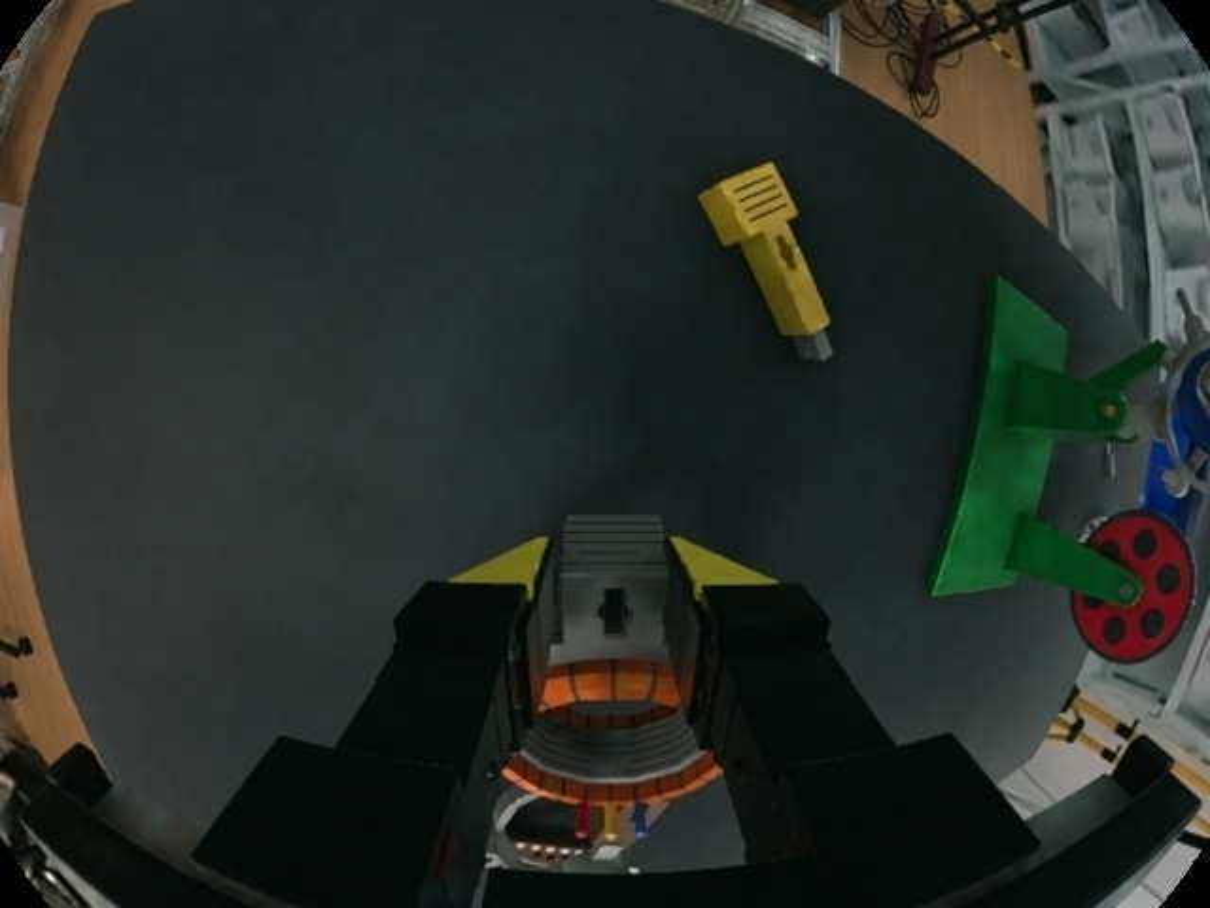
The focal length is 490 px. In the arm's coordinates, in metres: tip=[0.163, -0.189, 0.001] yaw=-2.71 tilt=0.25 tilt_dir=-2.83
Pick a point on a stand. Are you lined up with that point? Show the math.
Stand: at (1018, 405)
Spot straight below the gripper: (559, 476)
Offset right in the picture: about 0.303 m
Offset up in the picture: about 0.032 m
Picture right, in the arm's axes = (cos(yaw), sin(yaw)) = (cos(-2.71), sin(-2.71)) = (-0.908, -0.418)
Picture up, in the arm's axes = (-sin(yaw), cos(yaw)) = (0.418, -0.908)
Move = offset right * picture right + offset up * picture up = 0.303 * (-0.908, -0.418) + 0.032 * (0.418, -0.908) = (-0.262, -0.156) m
New position = tip + move = (0.163, -0.189) + (-0.262, -0.156) = (-0.099, -0.345) m
Length of the move = sqrt((-0.262)^2 + (-0.156)^2) = 0.305 m
Lined up (within 0.02 m)? 0.305 >= 0.02, so no
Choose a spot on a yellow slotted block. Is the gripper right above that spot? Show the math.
Yellow slotted block: at (745, 220)
Spot straight below the gripper: (559, 476)
Offset right in the picture: about 0.071 m
Offset up in the picture: about 0.107 m
Picture right, in the arm's axes = (cos(yaw), sin(yaw)) = (cos(-2.71), sin(-2.71)) = (-0.908, -0.418)
Picture up, in the arm's axes = (-sin(yaw), cos(yaw)) = (0.418, -0.908)
Move = offset right * picture right + offset up * picture up = 0.071 * (-0.908, -0.418) + 0.107 * (0.418, -0.908) = (-0.020, -0.127) m
New position = tip + move = (0.163, -0.189) + (-0.020, -0.127) = (0.143, -0.316) m
Length of the move = sqrt((-0.020)^2 + (-0.127)^2) = 0.129 m
Lined up (within 0.02 m)? 0.129 >= 0.02, so no
